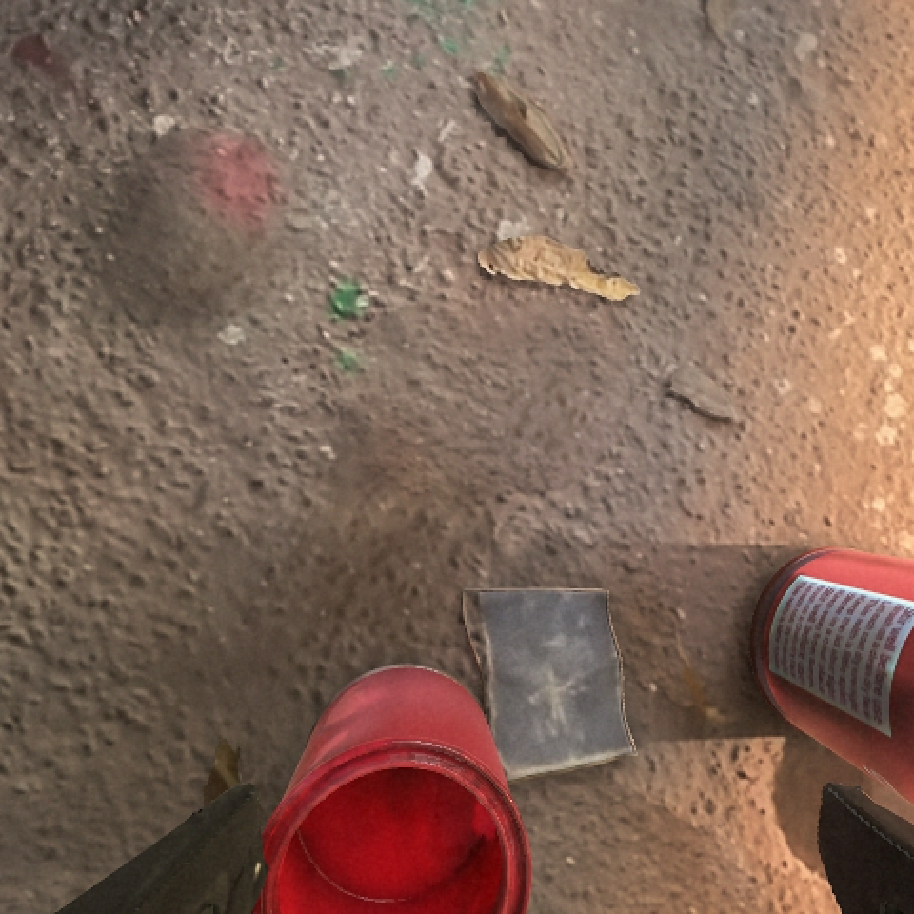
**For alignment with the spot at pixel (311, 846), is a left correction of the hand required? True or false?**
true

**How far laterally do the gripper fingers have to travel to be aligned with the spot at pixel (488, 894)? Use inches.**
left 0.4 in

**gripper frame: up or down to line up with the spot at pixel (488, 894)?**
down

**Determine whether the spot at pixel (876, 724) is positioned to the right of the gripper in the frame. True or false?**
true

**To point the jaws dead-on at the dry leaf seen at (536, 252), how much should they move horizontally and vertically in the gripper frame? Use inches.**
right 0.4 in; up 4.9 in

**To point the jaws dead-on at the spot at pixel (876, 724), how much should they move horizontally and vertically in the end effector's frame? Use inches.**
right 4.7 in; down 1.7 in

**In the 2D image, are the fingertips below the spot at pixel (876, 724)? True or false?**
true

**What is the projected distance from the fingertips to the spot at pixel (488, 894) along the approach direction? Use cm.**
6.5 cm

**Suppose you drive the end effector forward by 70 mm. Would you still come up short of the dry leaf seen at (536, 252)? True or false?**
true

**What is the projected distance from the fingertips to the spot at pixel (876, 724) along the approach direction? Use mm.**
73 mm

